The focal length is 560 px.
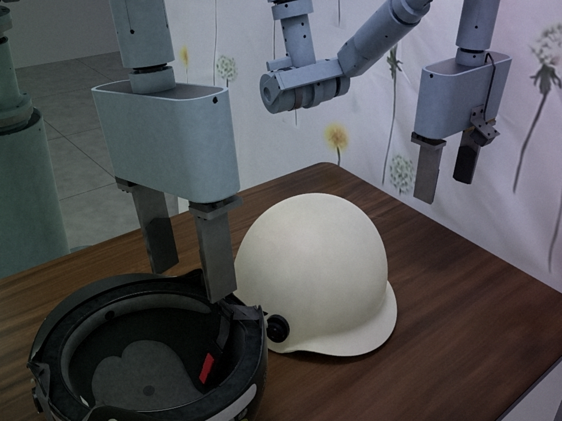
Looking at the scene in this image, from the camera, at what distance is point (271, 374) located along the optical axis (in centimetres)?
68.6

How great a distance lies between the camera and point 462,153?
0.817 meters

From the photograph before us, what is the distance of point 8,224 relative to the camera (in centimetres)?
101.9

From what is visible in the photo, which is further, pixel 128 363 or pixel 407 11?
pixel 407 11

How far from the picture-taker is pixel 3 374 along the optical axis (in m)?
0.667

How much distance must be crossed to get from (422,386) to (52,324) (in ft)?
1.421

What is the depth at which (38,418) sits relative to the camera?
0.617 metres

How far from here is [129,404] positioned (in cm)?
60.3

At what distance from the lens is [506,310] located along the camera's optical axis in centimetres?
80.9

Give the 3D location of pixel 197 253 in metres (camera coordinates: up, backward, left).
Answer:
(-0.068, -0.888, 0.133)

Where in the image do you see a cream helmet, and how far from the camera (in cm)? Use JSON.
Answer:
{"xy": [344, 302], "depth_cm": 68.0}

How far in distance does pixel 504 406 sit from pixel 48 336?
1.716 feet

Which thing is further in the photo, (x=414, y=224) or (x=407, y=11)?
(x=414, y=224)

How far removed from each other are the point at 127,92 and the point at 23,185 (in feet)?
2.081

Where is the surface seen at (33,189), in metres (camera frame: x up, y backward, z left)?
(0.037, -1.017, 0.451)

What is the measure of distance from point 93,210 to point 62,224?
4.126 feet

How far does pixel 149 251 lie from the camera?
0.550 metres
